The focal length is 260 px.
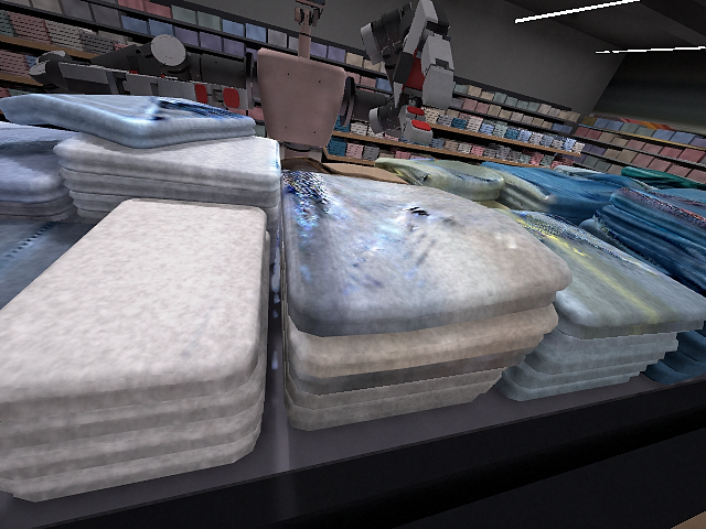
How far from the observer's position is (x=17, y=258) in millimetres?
177

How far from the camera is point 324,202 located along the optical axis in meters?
0.195

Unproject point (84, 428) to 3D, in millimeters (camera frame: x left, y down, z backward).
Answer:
(119, 72, -116)

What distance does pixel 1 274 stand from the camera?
16.4 cm

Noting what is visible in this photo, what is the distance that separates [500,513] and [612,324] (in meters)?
0.138

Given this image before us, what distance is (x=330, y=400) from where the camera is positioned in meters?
0.152

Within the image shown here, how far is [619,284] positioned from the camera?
0.207 metres

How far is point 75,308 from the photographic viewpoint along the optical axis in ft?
0.404

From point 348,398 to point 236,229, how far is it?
0.147m

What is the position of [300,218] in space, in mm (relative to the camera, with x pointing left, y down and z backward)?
(33, -29, -168)

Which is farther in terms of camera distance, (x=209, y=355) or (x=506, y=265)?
(x=506, y=265)

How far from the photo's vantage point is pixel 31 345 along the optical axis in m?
0.106

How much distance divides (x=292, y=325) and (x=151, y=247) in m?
0.115

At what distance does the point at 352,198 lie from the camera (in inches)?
8.29

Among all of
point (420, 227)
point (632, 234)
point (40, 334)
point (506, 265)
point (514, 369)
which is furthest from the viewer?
point (632, 234)

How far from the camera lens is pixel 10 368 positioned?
98 millimetres

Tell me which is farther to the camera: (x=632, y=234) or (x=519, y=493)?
(x=632, y=234)

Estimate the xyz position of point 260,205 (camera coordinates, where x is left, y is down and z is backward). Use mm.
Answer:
(91, -58, -260)

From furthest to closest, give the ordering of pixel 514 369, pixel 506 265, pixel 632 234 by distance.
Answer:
pixel 632 234 > pixel 514 369 > pixel 506 265

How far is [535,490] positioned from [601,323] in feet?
0.391

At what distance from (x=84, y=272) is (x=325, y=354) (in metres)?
0.139

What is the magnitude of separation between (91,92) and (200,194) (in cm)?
42.8

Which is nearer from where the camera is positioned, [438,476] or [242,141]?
[438,476]
